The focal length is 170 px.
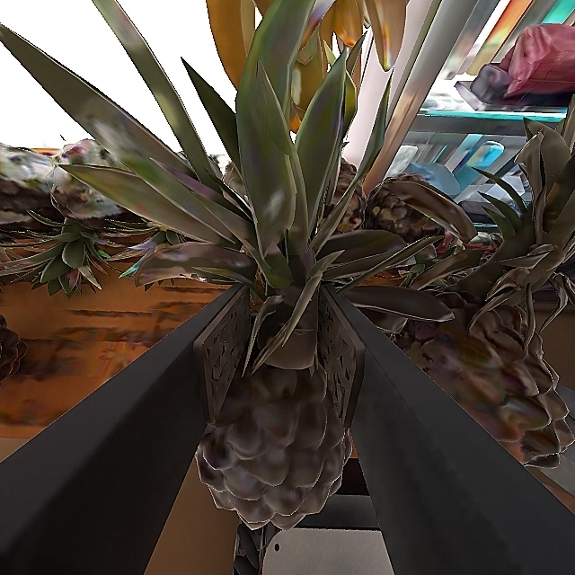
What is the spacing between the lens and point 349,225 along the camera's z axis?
185mm

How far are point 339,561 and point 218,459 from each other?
28.72 inches

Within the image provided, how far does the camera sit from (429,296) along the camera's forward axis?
0.07 metres

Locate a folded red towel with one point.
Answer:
[545, 60]

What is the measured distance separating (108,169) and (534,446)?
242 millimetres

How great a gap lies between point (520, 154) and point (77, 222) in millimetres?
356

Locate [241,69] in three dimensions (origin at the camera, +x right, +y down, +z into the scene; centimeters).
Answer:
(-4.6, -21.5, 16.6)

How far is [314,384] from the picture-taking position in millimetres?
77

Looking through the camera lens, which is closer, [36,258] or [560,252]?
[560,252]

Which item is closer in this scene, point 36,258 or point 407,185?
point 407,185

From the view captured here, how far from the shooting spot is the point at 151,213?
73mm

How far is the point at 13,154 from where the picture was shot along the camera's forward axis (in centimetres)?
17.7

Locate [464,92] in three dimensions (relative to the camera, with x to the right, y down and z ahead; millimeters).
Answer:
(382, -421, 364)

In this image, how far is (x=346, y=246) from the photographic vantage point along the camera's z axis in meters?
0.08

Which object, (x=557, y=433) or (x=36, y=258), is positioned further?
(x=36, y=258)

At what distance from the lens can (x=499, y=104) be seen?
0.33m

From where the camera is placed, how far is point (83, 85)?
0.176 ft

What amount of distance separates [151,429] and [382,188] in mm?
264
